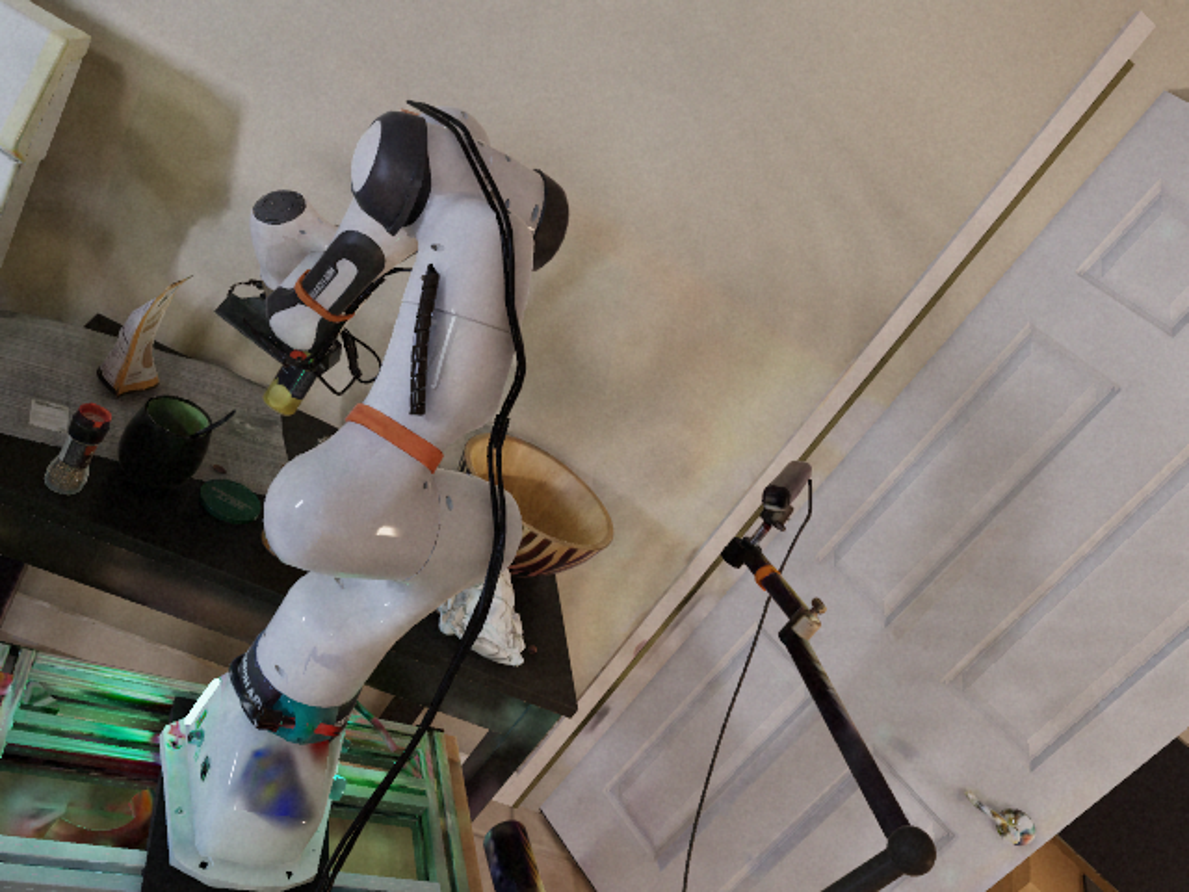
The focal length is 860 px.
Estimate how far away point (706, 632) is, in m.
1.940
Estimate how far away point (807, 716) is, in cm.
180.0
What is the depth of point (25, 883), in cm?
69.6
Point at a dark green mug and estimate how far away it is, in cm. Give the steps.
Location: (156, 445)
Opposite edges: (143, 486), (186, 399)
Span in the image = √((186 - 143)² + (486 - 399)²) = 97 px
Actual span ≈ 13.1 cm
Depth = focal length · actual span / span in the image = 860 · 13.1 / 97 = 116.1 cm
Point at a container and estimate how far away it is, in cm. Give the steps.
Location: (73, 452)
Opposite edges: (58, 492), (100, 405)
Span in the image = √((100 - 58)² + (492 - 405)²) = 97 px
Actual span ≈ 12.1 cm
Depth = focal length · actual span / span in the image = 860 · 12.1 / 97 = 107.3 cm
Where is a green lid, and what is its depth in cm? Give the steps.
Location: (231, 506)
Opposite edges: (200, 501), (259, 501)
Span in the image = 259 - 200 = 59 px
Actual span ≈ 8.6 cm
Depth = focal length · actual span / span in the image = 860 · 8.6 / 59 = 125.4 cm
